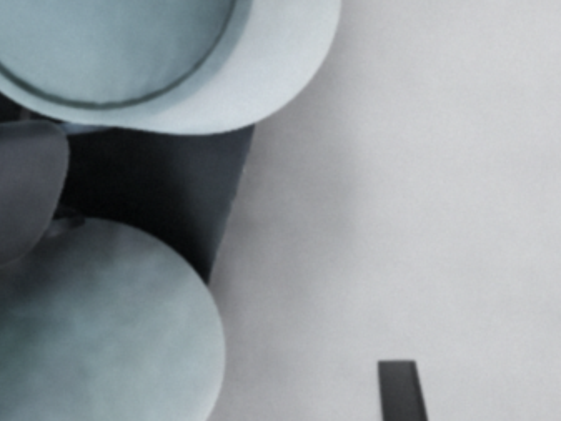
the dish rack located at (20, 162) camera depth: 22.8 cm
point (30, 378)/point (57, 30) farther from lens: point (30, 378)
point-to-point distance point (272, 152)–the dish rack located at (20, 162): 11.3 cm
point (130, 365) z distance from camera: 23.6 cm
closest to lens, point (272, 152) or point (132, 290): point (132, 290)
